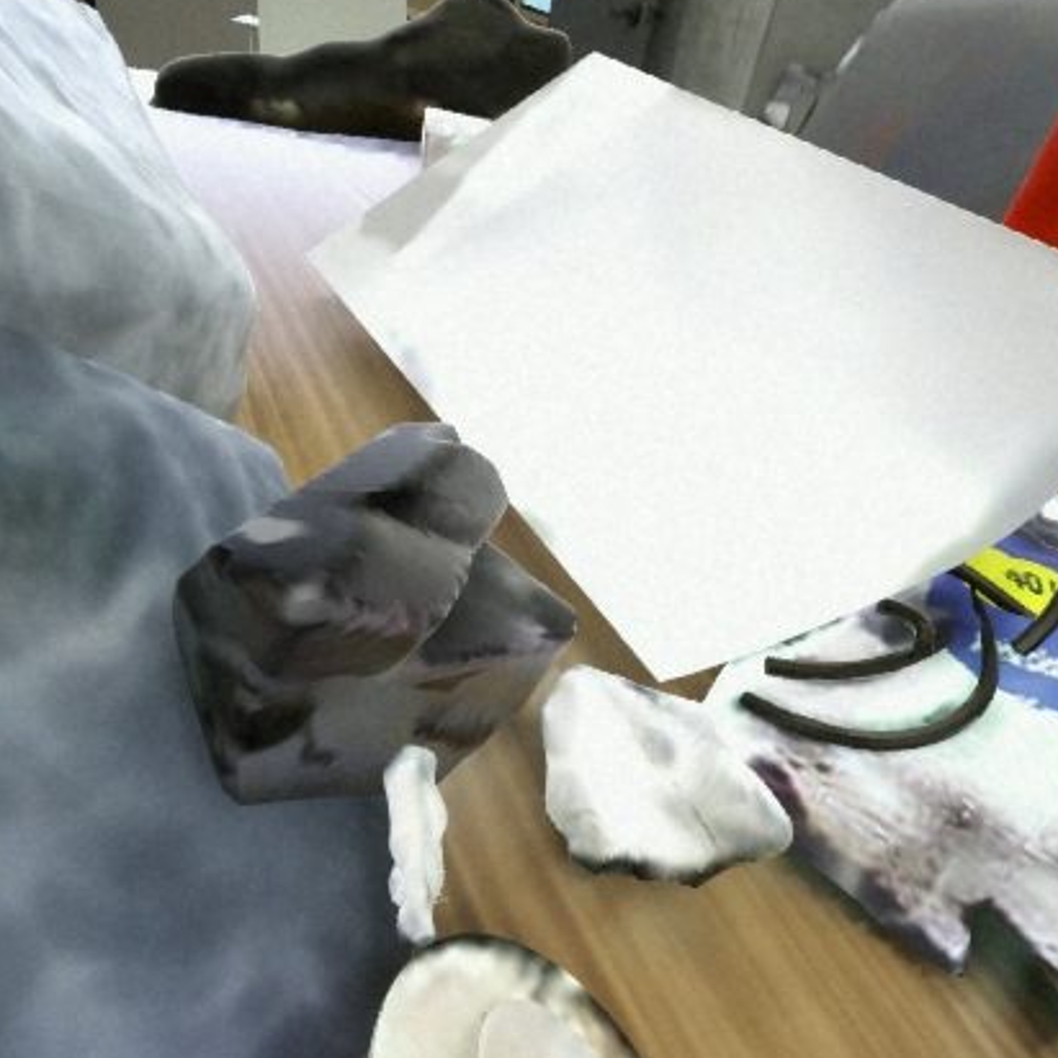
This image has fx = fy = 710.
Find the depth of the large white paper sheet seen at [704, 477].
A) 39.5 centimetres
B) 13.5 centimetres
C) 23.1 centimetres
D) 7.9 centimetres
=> C)
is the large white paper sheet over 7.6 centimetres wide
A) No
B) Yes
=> B)
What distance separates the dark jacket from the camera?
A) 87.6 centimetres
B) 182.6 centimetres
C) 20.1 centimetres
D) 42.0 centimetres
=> A)
